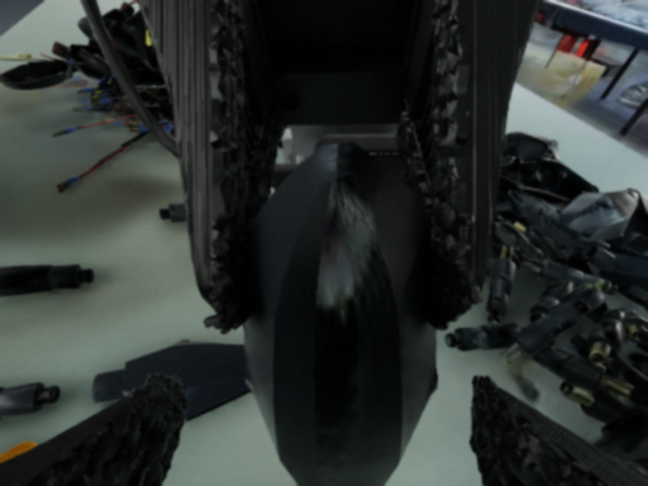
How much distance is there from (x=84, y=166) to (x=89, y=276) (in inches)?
6.24

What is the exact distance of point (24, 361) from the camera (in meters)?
0.20

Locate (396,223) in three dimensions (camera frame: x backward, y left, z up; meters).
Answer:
(-0.049, -0.010, 0.003)

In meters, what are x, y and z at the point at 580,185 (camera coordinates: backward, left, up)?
(-0.377, -0.283, 0.064)

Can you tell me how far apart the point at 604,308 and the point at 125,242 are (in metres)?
0.39

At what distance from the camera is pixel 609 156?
1.898 ft

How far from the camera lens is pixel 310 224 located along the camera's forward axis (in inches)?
1.76

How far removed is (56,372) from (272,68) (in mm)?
211

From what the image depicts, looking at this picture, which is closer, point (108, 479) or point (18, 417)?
point (108, 479)

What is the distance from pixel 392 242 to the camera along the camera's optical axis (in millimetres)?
48

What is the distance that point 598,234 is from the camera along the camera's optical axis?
29.2 cm

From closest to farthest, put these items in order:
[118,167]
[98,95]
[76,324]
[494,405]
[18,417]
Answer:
[494,405]
[18,417]
[76,324]
[118,167]
[98,95]

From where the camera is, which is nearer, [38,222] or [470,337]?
[470,337]

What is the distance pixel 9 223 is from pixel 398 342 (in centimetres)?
33.9

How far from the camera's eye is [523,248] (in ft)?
1.02

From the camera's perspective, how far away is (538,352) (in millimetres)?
246

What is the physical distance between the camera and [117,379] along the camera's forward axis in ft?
0.60
